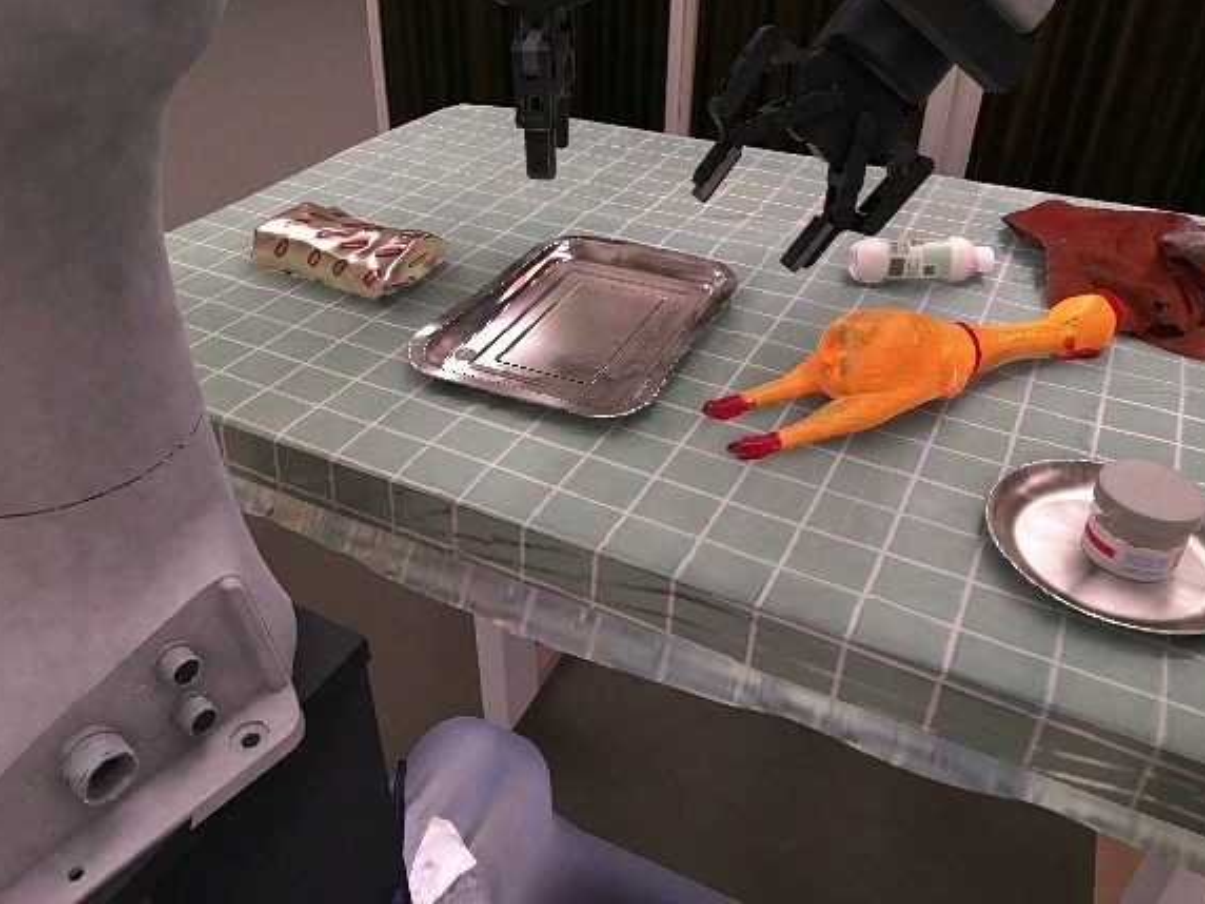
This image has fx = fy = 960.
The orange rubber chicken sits 613 mm from the camera.
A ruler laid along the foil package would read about 157 mm.
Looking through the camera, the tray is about 797 mm away.
